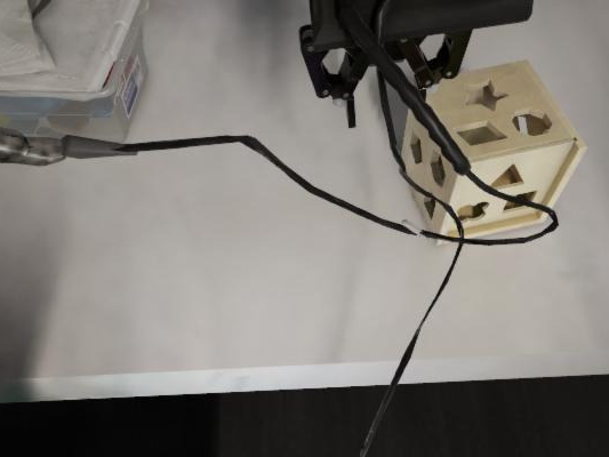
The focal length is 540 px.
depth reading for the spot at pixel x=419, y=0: 0.328 m
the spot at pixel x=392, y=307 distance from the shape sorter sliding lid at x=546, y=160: 0.233 m
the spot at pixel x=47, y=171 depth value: 0.765 m
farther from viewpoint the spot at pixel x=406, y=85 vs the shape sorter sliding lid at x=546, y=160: the shape sorter sliding lid at x=546, y=160
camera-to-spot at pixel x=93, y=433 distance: 1.596 m
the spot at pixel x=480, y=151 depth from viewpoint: 0.566 m
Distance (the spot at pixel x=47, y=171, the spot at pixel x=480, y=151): 0.585 m
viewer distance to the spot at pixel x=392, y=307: 0.626 m
